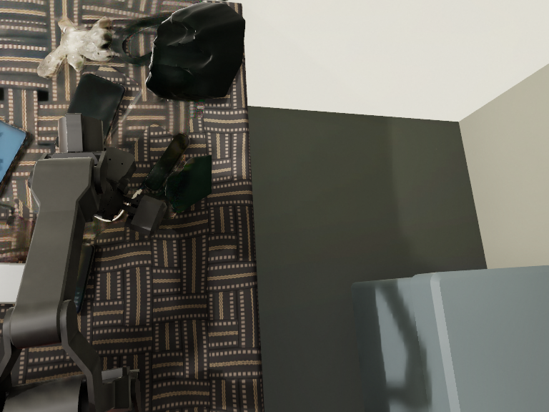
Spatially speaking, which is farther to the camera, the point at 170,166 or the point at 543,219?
the point at 543,219

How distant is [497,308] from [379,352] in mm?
356

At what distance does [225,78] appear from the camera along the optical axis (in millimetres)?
777

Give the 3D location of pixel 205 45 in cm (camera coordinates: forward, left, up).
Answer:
(76.0, 14.2, 33.1)

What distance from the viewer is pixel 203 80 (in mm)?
748

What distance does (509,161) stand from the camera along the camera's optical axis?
1288 mm

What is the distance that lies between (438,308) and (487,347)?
0.138 m

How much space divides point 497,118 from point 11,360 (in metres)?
1.516

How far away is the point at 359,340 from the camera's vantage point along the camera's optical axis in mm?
1191

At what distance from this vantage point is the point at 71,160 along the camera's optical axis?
43.9 cm

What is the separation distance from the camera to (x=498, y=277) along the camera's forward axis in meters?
0.864

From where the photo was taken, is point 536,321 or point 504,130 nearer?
point 536,321

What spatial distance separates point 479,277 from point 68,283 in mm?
842

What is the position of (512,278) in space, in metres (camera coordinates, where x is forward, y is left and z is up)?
(0.872, -0.562, -0.172)

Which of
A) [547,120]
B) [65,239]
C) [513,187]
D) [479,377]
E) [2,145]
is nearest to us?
[65,239]

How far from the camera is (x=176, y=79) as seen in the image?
74.7 cm

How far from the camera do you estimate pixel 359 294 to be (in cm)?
118.6

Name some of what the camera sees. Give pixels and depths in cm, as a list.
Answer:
- dark keypad phone (161, 174): 74.6 cm
- dark green flat polygon (184, 184): 74.1 cm
